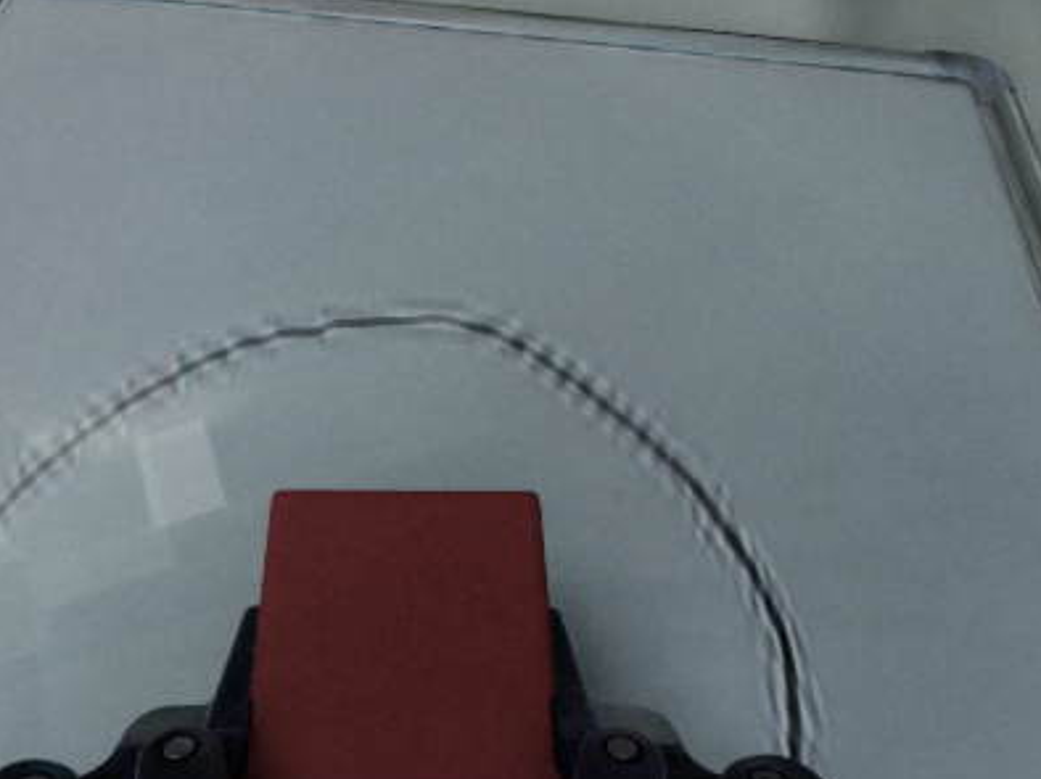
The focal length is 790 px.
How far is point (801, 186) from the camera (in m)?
0.27
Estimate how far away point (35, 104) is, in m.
0.28
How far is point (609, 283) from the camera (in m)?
0.24
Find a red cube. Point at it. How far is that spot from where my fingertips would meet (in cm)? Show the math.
Where the fingertips would meet: at (405, 640), depth ≈ 16.1 cm
Red cube: at (408, 709), depth ≈ 12.6 cm
Forward = object depth - fingertip depth = 12.6 - 16.1 = -3.5 cm
Right of the fingertips ≈ 0.1 cm
Down from the fingertips ≈ -0.3 cm
Straight-line distance = √(forward² + right² + down²) = √((-3.5)² + 0.1² + (-0.3)²) = 3.5 cm
